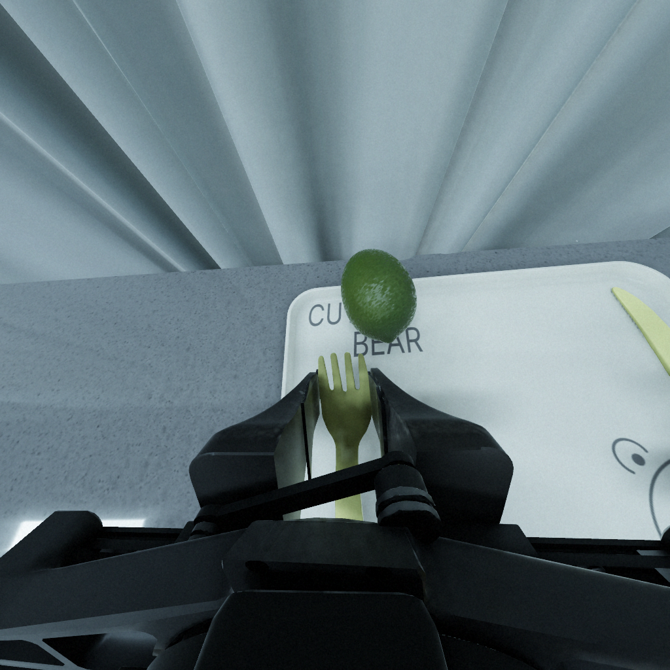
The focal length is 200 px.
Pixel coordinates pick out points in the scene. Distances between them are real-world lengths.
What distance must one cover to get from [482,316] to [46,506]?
424 millimetres

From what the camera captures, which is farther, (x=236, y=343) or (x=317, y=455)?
(x=236, y=343)

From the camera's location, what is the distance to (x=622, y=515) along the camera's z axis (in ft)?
0.427

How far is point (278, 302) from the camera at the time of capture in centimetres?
23.4

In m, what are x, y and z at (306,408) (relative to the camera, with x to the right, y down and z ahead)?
(-0.011, 0.029, 0.078)

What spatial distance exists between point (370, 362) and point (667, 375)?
24.2 cm

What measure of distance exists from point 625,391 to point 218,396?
35.1 centimetres

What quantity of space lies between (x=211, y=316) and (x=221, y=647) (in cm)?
26.3

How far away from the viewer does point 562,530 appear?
0.425 ft

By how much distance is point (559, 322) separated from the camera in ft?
0.623

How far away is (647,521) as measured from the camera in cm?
12.8

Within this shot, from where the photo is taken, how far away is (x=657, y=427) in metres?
0.148

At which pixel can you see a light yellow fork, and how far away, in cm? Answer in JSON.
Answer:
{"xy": [352, 416], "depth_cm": 10.4}

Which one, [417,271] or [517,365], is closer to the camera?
[517,365]

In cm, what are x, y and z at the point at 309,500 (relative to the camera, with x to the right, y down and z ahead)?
(-0.5, 3.3, 3.9)

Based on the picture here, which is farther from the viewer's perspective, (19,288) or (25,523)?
(19,288)

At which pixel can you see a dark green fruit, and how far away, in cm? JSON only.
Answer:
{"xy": [373, 308], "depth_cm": 15.2}

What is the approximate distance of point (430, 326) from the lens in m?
0.200

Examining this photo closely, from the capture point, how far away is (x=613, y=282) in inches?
8.00

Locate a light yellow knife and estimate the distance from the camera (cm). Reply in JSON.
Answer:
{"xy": [653, 331], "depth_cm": 17.6}
